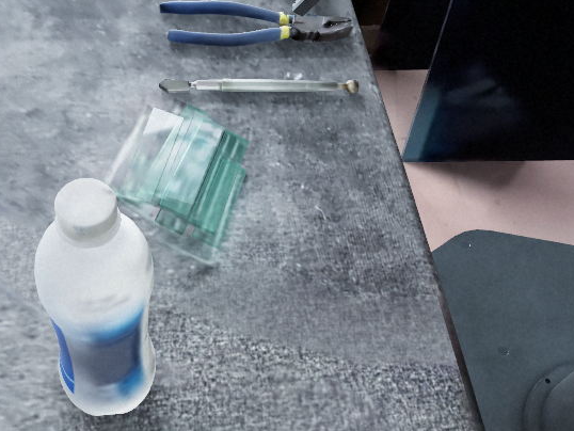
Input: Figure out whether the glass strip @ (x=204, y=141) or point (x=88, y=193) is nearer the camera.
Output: point (x=88, y=193)
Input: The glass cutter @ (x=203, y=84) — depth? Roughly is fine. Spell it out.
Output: sixty-six centimetres
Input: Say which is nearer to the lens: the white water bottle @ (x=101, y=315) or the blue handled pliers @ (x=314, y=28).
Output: the white water bottle
